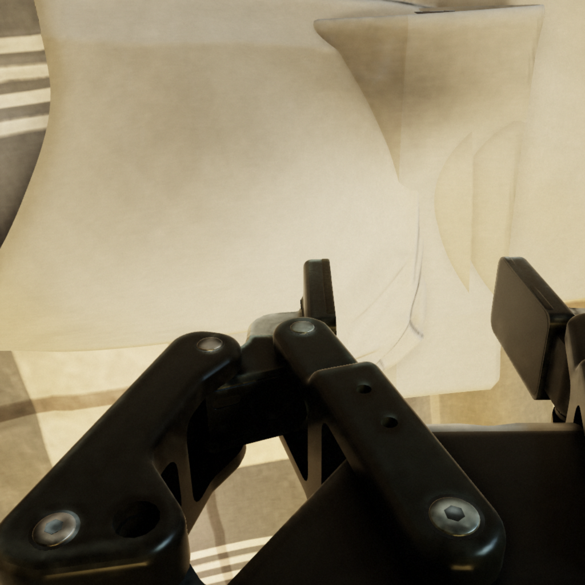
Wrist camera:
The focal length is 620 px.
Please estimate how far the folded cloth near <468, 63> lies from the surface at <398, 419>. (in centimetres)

Approximately 19.2 cm.

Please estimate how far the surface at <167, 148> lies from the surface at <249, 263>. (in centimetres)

Approximately 5.3 cm.

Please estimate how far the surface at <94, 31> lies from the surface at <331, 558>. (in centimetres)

Approximately 18.8 cm.

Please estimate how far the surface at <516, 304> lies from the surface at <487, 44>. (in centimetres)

Approximately 13.0 cm.

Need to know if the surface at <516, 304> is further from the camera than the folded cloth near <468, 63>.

No.

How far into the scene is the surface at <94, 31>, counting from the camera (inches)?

Approximately 8.0 in.

